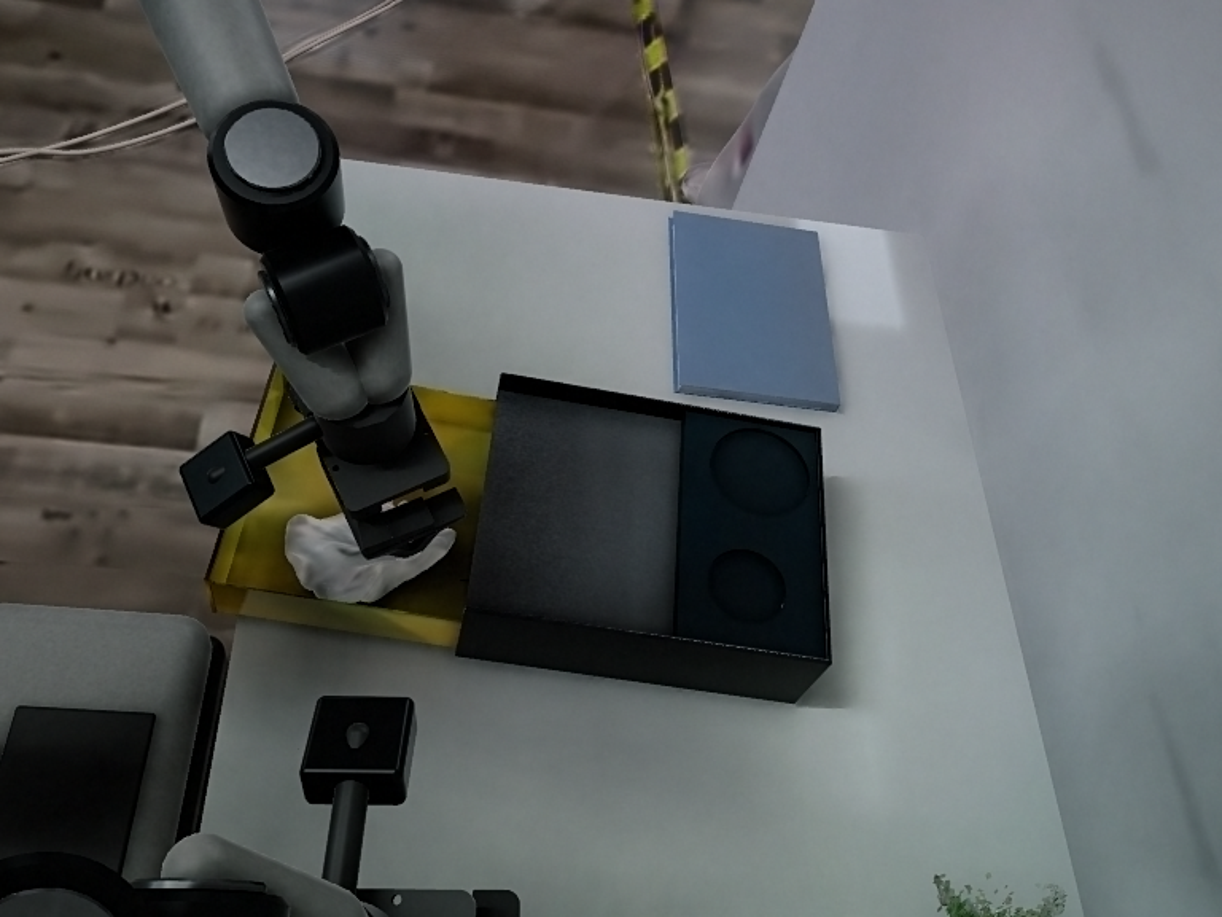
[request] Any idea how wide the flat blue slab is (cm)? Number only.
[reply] 14.9
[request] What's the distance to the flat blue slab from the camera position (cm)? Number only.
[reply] 99.3
